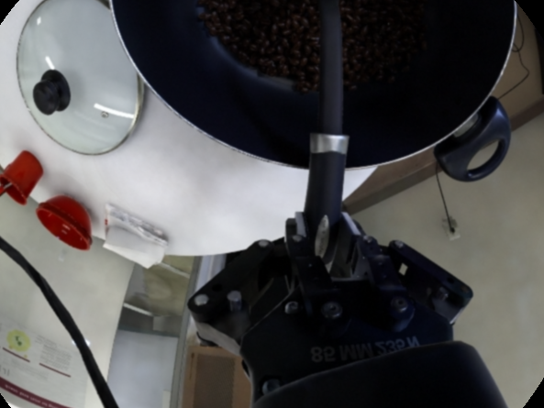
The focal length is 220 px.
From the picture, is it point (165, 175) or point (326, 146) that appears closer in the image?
point (326, 146)

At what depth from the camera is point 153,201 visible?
1.174ft

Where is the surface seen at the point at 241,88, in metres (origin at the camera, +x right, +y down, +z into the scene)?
(-0.028, -0.109, 0.190)

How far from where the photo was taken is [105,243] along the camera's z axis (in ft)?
1.22

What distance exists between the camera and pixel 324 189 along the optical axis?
0.14 meters

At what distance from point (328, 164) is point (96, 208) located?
0.49 m

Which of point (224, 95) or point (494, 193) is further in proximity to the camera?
point (494, 193)

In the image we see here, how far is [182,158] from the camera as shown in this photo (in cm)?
28.5

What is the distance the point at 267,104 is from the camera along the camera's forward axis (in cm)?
19.7

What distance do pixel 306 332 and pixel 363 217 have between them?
1358mm

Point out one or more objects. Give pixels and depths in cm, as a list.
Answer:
- white folded cloths (120,217): 38.6 cm
- coffee beans (379,77): 17.4 cm
- cooking spoon (328,215): 14.4 cm
- white folded towel (125,245): 40.3 cm
- red bowl (52,223): 35.7 cm

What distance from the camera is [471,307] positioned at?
2.019 ft

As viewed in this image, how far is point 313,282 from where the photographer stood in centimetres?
8.1

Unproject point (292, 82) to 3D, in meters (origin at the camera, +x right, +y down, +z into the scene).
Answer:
(0.021, -0.122, 0.201)

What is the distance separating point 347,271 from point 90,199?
3.490 ft

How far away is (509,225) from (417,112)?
1.12 metres

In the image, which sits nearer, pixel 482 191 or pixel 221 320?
pixel 221 320

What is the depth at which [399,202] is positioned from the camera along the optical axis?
3.837 ft
